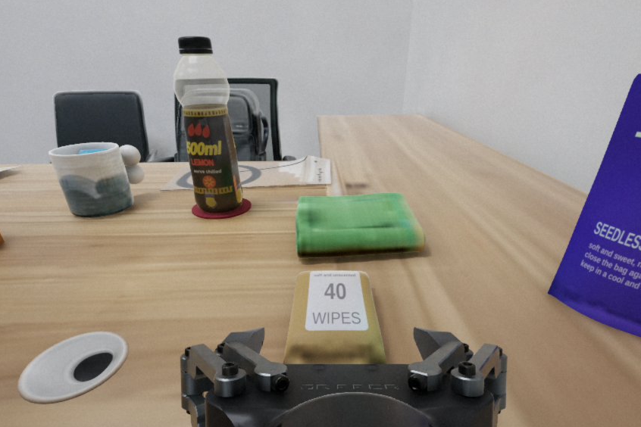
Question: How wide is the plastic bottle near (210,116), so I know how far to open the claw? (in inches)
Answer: 2.5 inches.

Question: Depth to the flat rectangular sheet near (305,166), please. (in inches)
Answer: 29.9 inches.

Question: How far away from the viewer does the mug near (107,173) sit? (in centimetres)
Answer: 51.1 centimetres.

